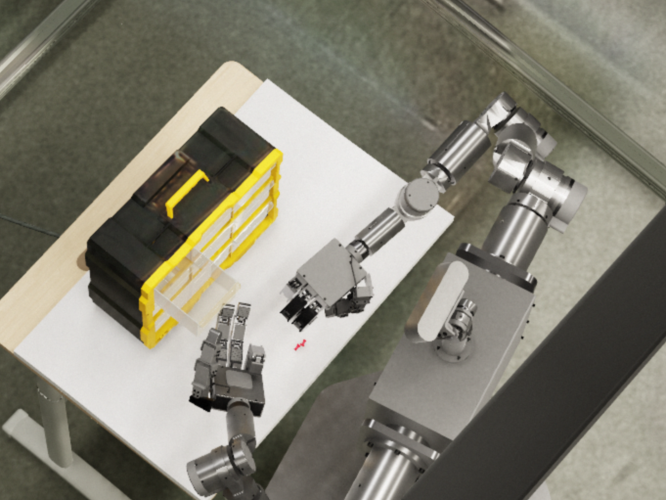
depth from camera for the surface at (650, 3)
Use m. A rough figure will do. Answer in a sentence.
I'd say 5.9 m.
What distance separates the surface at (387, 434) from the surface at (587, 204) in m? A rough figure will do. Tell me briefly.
Close to 1.8 m.
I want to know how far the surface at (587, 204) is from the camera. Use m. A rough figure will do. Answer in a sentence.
It's roughly 5.6 m from the lens.
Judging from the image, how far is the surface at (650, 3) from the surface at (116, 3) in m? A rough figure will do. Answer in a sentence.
I'd say 1.3 m.
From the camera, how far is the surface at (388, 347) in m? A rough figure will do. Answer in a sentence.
I'd estimate 5.4 m.
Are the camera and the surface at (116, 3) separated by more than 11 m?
No
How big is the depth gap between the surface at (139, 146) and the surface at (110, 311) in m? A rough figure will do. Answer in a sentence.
I'd say 1.1 m.
